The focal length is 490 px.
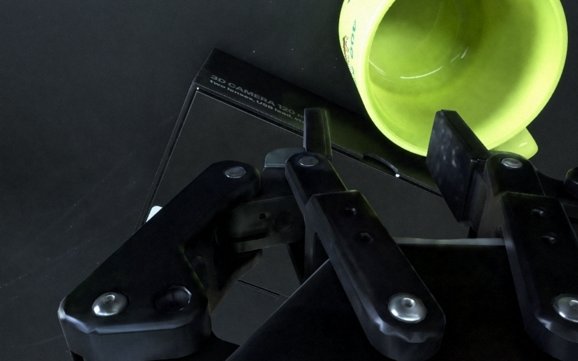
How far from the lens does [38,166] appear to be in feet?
1.069

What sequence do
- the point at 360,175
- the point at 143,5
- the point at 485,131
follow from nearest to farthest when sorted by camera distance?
1. the point at 485,131
2. the point at 360,175
3. the point at 143,5

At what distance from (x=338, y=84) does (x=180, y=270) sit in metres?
0.233

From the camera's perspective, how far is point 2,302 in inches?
14.89

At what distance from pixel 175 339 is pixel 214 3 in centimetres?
24.0

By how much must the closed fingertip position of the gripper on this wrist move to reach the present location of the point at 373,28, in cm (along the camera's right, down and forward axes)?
(0.3, -4.4, 2.3)

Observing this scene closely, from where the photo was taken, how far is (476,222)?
0.132 meters

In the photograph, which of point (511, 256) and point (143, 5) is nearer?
point (511, 256)

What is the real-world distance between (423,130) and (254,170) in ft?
0.457

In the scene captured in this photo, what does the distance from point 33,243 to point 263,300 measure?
0.175 metres

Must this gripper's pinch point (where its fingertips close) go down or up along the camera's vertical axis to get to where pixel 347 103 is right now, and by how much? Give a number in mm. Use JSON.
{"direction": "up", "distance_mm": 33}

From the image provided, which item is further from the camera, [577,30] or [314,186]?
[577,30]

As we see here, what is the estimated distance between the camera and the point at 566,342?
71mm

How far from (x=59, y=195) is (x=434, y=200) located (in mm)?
249

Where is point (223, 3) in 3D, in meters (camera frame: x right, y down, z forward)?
(-0.038, -0.102, 0.279)

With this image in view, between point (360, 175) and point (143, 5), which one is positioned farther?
point (143, 5)

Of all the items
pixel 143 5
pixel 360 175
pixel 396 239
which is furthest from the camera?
pixel 143 5

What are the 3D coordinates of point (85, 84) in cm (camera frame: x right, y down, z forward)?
(-12.6, -6.0, 30.0)

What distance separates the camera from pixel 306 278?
0.372 feet

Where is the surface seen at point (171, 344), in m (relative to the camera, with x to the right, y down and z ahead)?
(-0.019, 0.027, 0.078)

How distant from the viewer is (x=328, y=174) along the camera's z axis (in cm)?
11.8

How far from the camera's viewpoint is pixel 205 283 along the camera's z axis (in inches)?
4.23

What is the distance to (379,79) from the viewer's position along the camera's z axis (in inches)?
11.34

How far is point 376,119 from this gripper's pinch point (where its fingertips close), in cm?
4.2

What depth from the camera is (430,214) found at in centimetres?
25.6

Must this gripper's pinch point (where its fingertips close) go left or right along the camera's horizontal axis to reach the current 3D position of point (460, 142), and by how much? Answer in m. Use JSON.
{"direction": "right", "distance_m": 0.019}

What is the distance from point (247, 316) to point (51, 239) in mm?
158
